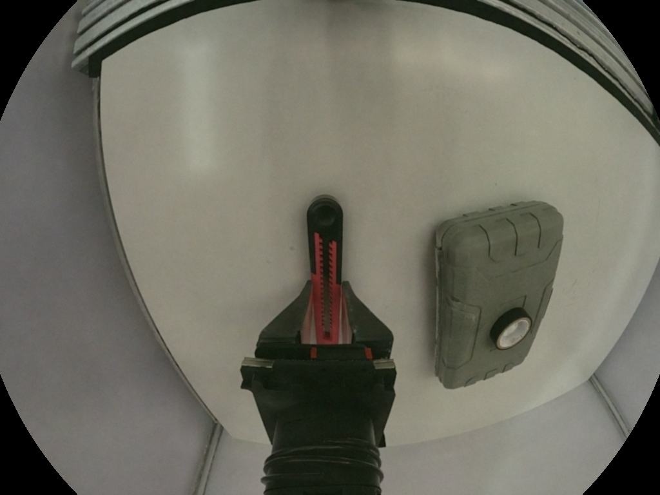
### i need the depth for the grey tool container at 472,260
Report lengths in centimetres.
roughly 15 cm

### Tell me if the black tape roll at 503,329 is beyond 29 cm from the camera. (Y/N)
N

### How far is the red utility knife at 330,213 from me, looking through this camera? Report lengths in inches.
roughly 6 in

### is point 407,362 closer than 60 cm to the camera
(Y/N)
Y

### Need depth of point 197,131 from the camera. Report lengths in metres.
roughly 0.16 m

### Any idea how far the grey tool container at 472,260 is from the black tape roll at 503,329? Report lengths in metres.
roughly 0.08 m

